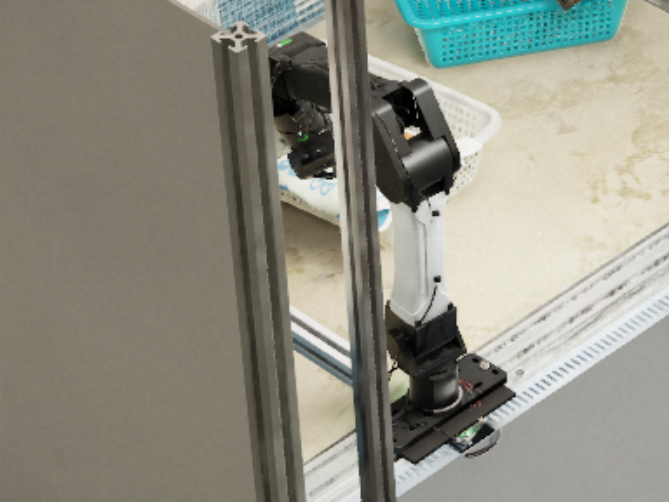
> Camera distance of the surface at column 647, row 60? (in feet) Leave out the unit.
16.2
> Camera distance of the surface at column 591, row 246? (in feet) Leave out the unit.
15.1
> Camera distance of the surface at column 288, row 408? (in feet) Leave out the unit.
11.9
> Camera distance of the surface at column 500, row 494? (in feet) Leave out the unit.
13.9
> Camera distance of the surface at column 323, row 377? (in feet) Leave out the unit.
14.5
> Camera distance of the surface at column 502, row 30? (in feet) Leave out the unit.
16.5
